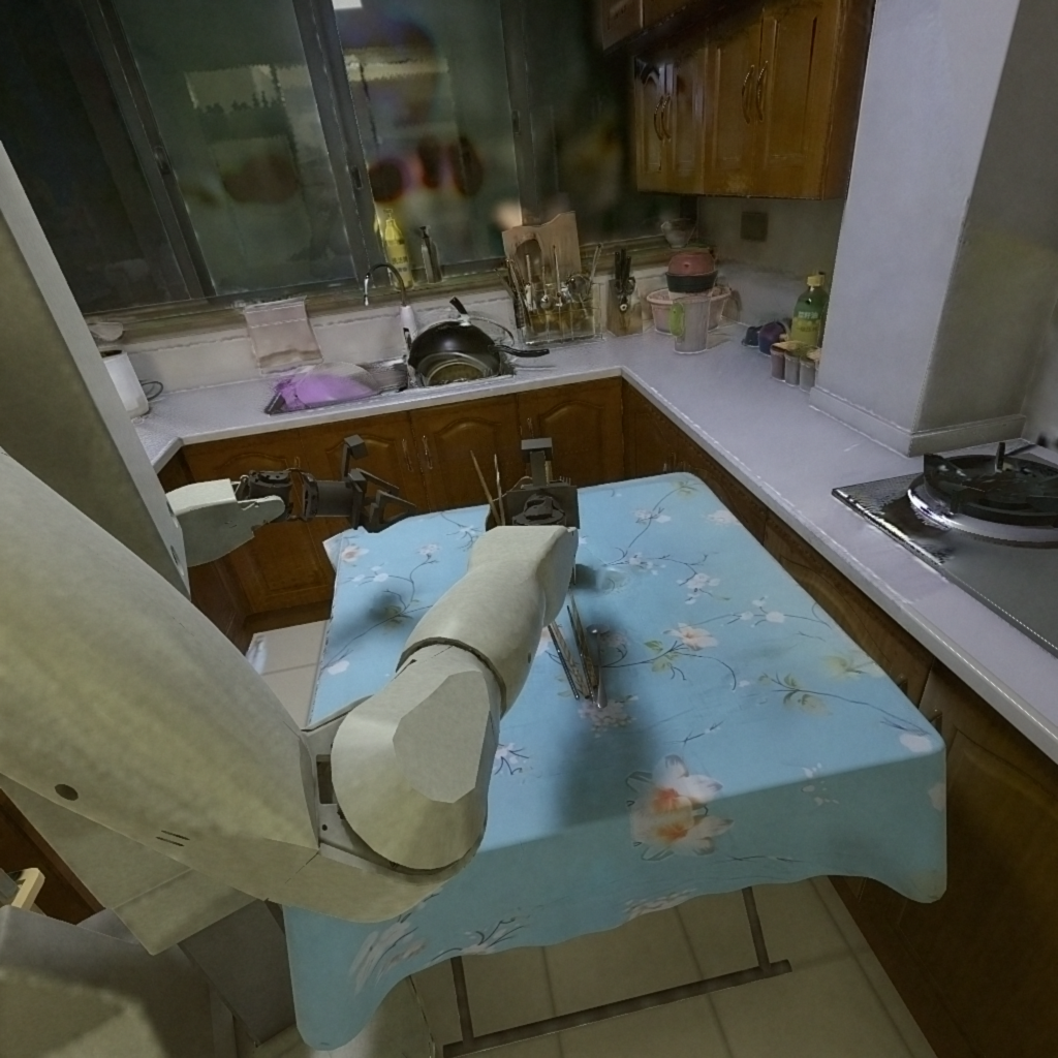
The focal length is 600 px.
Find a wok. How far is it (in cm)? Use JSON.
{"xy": [427, 367], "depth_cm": 201.0}
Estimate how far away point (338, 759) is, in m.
0.333
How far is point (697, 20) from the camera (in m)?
1.683
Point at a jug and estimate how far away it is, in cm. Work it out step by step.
Pixel: (695, 334)
Edges: (690, 296), (690, 352)
Size in pixels = 352 - 296 = 56 px
Actual size: about 19.8 cm
Distance from the camera = focal length * actual size / size in pixels = 600 * 19.8 / 56 = 212.1 cm
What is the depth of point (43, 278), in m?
0.481
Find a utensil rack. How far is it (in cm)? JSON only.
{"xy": [578, 328], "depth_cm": 231.5}
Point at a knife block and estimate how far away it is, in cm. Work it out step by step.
Pixel: (624, 315)
Edges: (622, 248), (624, 335)
Size in pixels = sqrt((624 - 622)^2 + (335 - 248)^2) = 87 px
Actual size: about 31.0 cm
Distance from the camera = focal length * actual size / size in pixels = 600 * 31.0 / 87 = 213.8 cm
